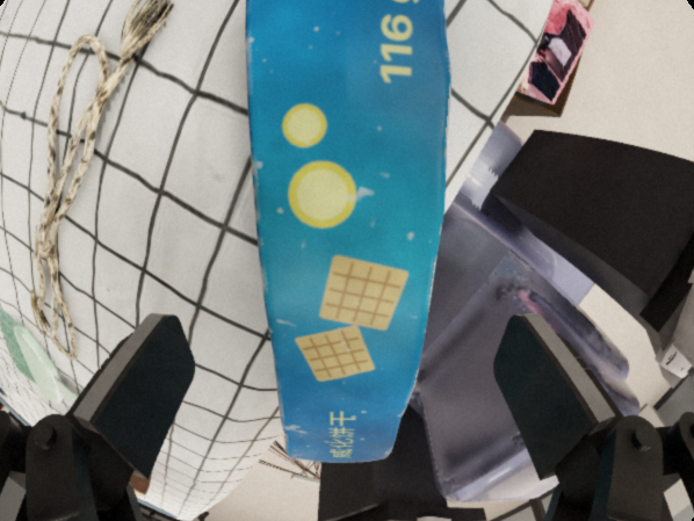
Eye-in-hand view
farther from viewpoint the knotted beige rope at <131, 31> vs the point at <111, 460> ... knotted beige rope at <131, 31>
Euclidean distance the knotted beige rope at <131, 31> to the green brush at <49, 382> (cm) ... 33.1
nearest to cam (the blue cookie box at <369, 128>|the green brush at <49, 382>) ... blue cookie box
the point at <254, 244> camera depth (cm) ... 12.5
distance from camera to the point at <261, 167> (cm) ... 6.6
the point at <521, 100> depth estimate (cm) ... 48.2
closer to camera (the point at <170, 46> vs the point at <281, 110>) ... point at <281, 110>
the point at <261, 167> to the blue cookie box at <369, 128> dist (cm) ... 2.7
